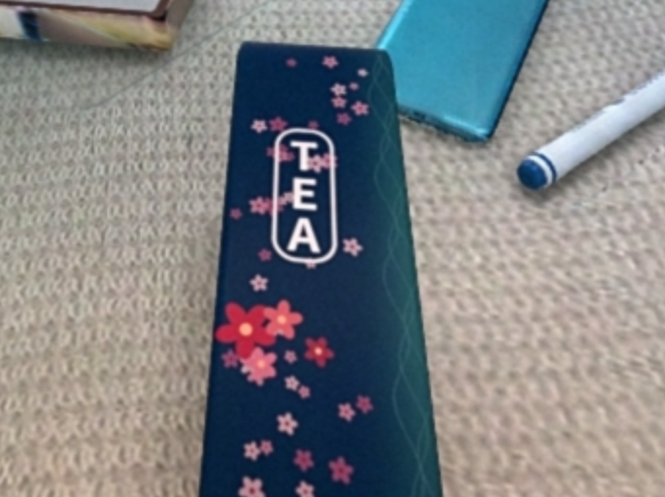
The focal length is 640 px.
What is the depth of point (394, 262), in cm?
17.0
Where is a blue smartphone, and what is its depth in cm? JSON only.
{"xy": [449, 47], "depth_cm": 31.3}
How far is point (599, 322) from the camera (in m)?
0.24
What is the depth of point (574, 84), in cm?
30.9
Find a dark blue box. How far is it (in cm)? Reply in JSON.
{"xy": [309, 412], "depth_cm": 14.8}
